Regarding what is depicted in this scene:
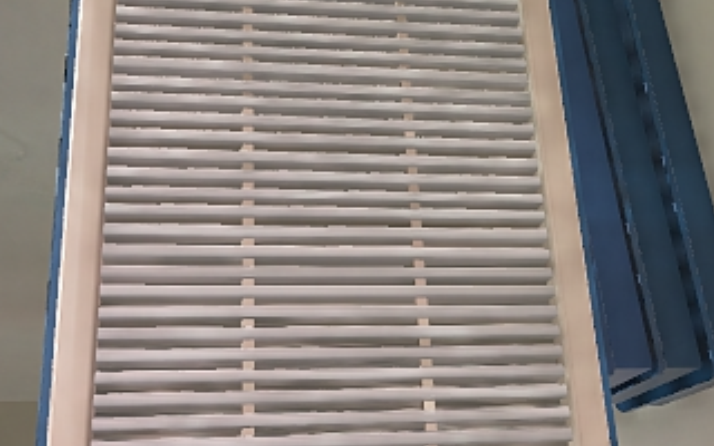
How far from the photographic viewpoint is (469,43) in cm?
14.0

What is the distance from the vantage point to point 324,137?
13.0 centimetres

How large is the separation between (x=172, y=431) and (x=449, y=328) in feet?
0.138

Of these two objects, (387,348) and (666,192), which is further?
(666,192)

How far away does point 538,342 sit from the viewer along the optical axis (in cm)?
13.0

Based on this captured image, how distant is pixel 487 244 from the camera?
133 mm

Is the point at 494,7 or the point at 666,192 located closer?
the point at 494,7

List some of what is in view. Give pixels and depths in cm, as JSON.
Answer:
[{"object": "blue filter", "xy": [641, 224], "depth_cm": 31.6}]

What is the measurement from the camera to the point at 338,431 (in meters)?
0.120

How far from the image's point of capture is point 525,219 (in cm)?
13.3

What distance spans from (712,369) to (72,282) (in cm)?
24.5

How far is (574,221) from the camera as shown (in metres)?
0.133

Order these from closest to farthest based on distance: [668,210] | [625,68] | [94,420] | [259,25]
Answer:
[94,420] < [259,25] < [668,210] < [625,68]

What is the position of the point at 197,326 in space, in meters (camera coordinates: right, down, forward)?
(-0.023, 0.015, 0.120)

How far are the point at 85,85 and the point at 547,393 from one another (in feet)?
0.271

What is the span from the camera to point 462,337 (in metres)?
0.126

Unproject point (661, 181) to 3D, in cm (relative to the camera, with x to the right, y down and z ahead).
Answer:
(11.7, -1.6, 32.5)
